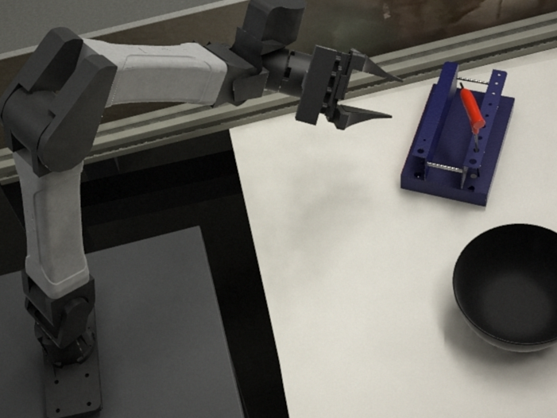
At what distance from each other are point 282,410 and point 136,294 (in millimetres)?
893

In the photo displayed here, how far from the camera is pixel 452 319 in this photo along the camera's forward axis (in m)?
1.184

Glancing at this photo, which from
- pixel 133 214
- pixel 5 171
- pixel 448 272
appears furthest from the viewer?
pixel 133 214

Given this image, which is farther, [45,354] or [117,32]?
[117,32]

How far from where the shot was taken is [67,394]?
45.12 inches

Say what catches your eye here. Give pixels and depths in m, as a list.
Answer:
- blue block (442,130): 1.332 m
- black bowl (545,304): 1.176 m

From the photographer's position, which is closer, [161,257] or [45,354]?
[45,354]

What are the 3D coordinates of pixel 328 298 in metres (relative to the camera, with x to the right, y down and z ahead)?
(0.066, 0.119, 1.220)

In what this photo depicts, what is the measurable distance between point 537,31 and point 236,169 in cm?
58.0

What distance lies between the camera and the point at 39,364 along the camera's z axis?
1202 mm

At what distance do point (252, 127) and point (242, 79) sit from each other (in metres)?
0.342

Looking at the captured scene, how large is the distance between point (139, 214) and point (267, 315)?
60.0cm

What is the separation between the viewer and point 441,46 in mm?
1424

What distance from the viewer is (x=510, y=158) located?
4.360 feet

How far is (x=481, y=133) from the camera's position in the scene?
125.6 centimetres

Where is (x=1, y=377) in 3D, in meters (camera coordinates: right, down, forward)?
(-0.368, 0.223, 1.196)

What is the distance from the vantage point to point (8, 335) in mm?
1233

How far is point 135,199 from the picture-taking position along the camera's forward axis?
5.495 feet
